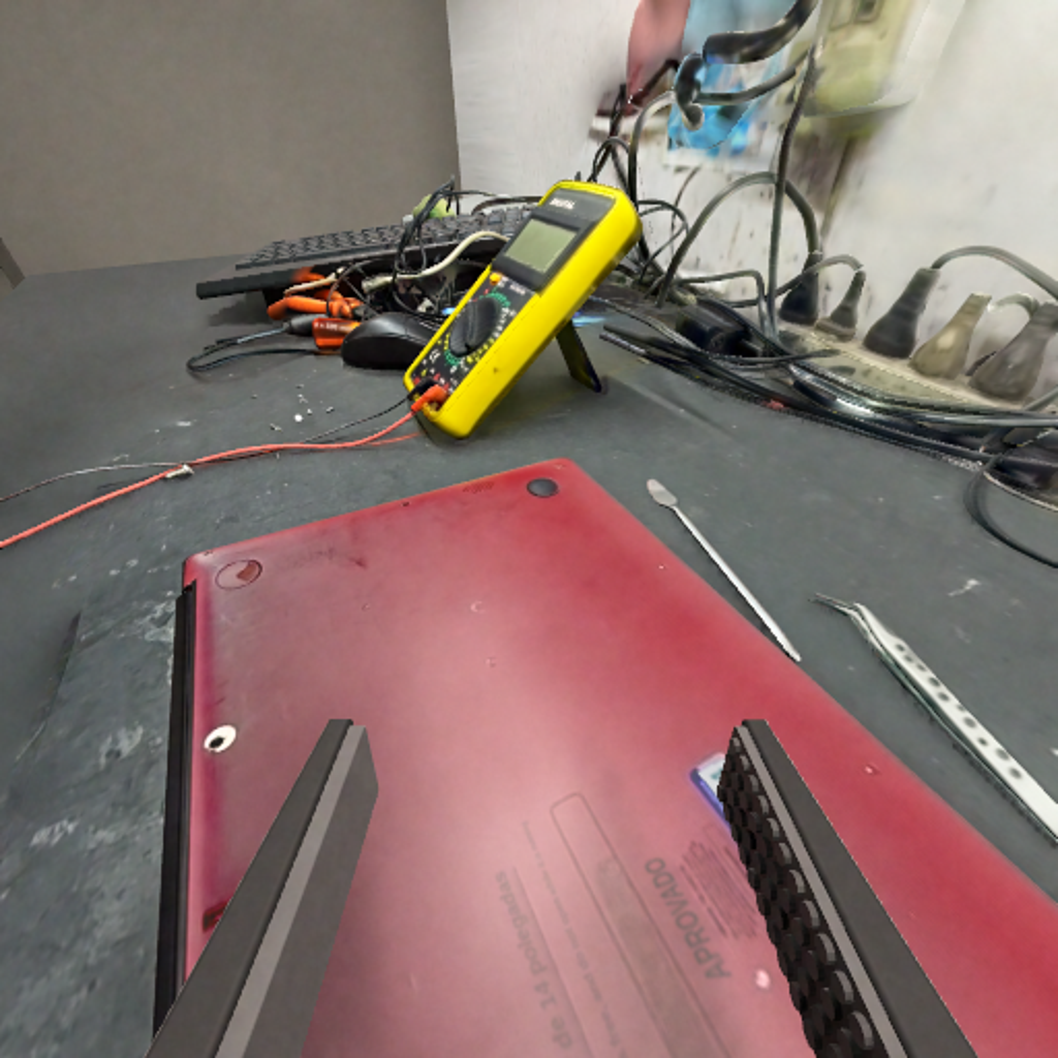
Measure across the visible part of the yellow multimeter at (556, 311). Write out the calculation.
Real size ≈ 19.0 cm
Endpoints: (457, 439), (636, 211)
Size in pixels = √((636 − 457)² + (439 − 211)²) = 290 px
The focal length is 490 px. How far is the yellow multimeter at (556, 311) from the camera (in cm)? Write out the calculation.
Depth = focal length × real size / size in pixels = 490 × 19.0 / 290 = 32.1 cm
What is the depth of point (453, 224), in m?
0.569
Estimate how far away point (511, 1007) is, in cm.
11.7
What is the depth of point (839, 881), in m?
0.070
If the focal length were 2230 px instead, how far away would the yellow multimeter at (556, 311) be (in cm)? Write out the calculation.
Depth = focal length × real size / size in pixels = 2230 × 19.0 / 290 = 146.1 cm
